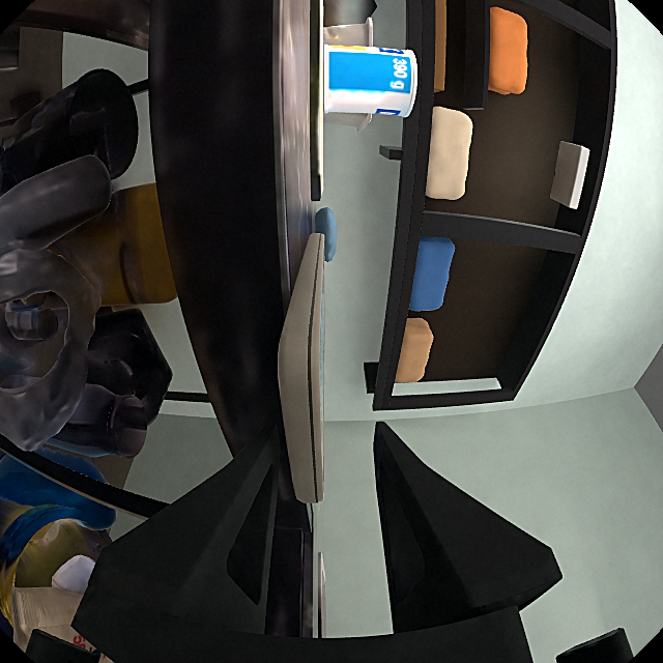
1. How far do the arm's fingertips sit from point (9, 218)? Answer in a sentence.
Measured at the fingertips, my distance to point (9, 218) is 386 mm.
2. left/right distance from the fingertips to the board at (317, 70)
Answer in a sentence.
The side offset from the fingertips to the board at (317, 70) works out to 7 mm to the left.
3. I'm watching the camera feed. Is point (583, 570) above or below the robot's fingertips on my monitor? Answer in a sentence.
In the picture, point (583, 570) is below the robot's fingertips.
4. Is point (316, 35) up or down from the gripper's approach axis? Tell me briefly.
It's up.
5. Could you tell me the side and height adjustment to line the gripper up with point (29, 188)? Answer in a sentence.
In the plane at right angles to the fingers, the tool must move to align with point (29, 188) by 315 mm to the left and 136 mm up.
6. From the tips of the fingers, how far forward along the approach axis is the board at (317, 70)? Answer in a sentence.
Counting only the direction the gripper points, the board at (317, 70) is ahead of the jaw tips by 163 mm.
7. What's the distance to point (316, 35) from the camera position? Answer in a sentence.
Seen from the camera, point (316, 35) lies at a depth of 156 mm.
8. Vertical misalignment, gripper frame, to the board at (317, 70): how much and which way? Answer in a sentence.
According to the wrist camera, the board at (317, 70) sits relative to the claw's center line at 181 mm up.
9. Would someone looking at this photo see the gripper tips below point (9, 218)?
Yes.
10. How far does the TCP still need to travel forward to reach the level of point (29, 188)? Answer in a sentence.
In the gripper's forward direction, the gap from the tips to point (29, 188) measures 156 mm.
